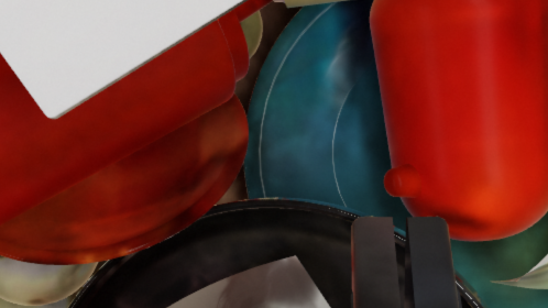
The depth of point (394, 158) is 0.284 meters.
The extra depth of point (349, 195) over point (440, 260) is 0.118 meters.
Out of point (293, 185) and point (467, 141), the one further from the camera is point (293, 185).
